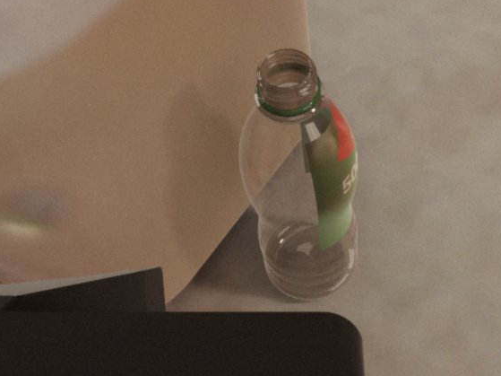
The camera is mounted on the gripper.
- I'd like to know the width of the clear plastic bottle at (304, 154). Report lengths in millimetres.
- around 60 mm
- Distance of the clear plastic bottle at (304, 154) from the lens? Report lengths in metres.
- around 0.344 m
